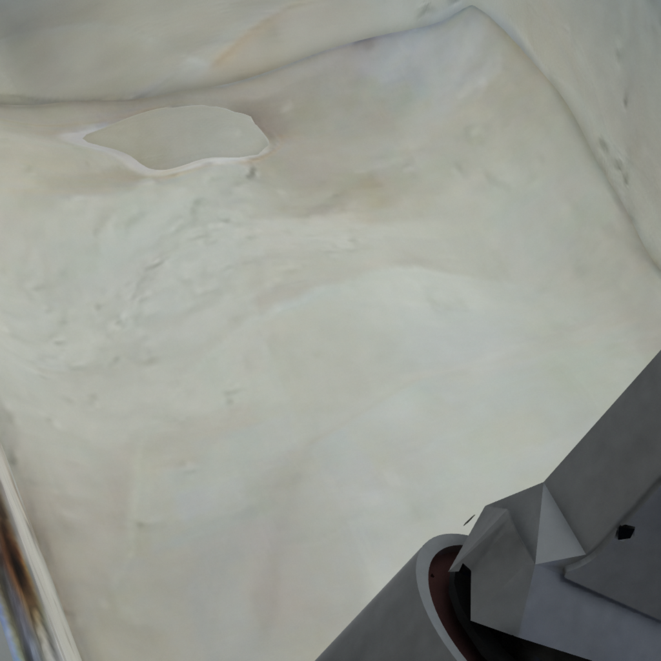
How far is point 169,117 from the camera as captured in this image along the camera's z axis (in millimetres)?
1068

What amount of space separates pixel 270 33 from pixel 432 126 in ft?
0.281

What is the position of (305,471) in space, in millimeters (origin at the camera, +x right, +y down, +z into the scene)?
(-10, 53, 920)

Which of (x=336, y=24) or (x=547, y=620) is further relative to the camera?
(x=336, y=24)

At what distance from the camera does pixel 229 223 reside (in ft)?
3.326

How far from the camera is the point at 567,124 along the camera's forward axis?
1053mm

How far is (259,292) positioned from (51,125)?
0.147 m

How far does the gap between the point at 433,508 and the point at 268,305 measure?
122 mm

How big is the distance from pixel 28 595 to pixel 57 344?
0.854 ft

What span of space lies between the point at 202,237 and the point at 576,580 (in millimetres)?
570

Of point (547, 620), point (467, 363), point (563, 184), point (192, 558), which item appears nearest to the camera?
point (547, 620)

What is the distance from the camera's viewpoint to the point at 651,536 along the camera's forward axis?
448 millimetres

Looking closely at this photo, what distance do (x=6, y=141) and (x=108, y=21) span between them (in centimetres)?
7.8

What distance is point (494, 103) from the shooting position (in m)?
1.081

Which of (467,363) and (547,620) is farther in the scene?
(467,363)

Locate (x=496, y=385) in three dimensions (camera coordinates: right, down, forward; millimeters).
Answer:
(64, 21, 954)

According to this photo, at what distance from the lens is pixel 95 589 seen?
2.876ft

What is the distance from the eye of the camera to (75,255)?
3.316ft

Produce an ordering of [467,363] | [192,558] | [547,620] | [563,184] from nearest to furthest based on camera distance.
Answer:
[547,620]
[192,558]
[467,363]
[563,184]

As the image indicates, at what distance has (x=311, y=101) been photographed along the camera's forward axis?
109.4 centimetres

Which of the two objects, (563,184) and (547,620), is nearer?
(547,620)

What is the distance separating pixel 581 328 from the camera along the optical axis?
984 millimetres

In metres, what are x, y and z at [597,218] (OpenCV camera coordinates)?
(0.111, -0.046, 1.022)
